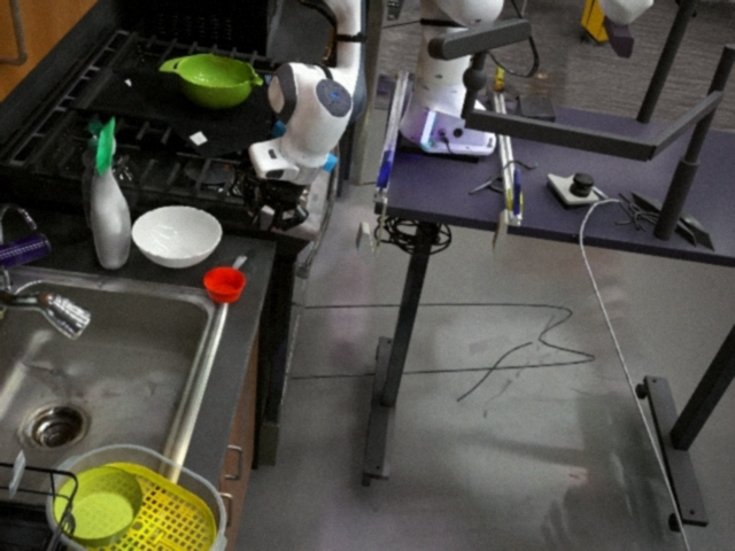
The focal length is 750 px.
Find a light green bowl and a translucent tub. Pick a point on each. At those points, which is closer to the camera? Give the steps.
Light green bowl: pixel (236, 87), depth ≈ 178.7 cm
Translucent tub: pixel (217, 512), depth ≈ 107.5 cm
Comparison: 107.5 < 178.7
Answer: translucent tub
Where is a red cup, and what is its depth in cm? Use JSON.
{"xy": [216, 278], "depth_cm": 150.3}
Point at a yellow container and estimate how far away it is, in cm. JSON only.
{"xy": [172, 489], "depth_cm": 112.0}
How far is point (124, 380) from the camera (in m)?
1.461
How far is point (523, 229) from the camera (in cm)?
151.8
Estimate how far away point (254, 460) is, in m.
2.149
